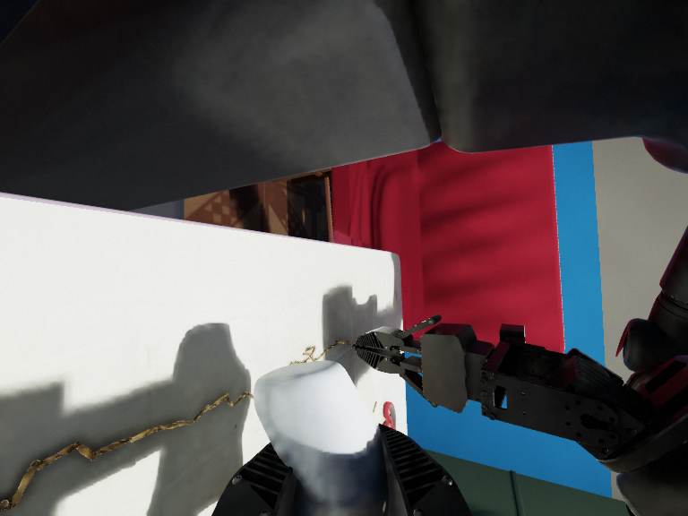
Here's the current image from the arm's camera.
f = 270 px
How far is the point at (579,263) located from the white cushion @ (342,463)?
About 1.753 meters, straight-line.
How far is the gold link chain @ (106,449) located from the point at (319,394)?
About 0.109 meters, straight-line.
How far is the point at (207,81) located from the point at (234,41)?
About 0.030 meters, straight-line.
